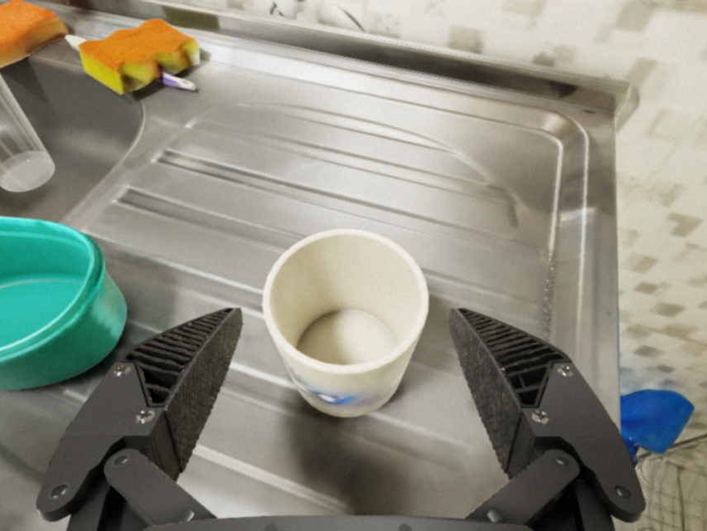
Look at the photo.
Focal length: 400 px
Depth-wise, the point at 651,409 exceeds the orange sponge located at 161,51 by 33.7 cm.
Looking at the point at 167,2 and the painted cup located at 346,310, what sits nearer the lens is the painted cup located at 346,310.
Of the two, the point at 558,280 and the point at 355,411, the farther is the point at 558,280.
The teal plastic tub located at 12,323 is at a depth of 26.8 cm.
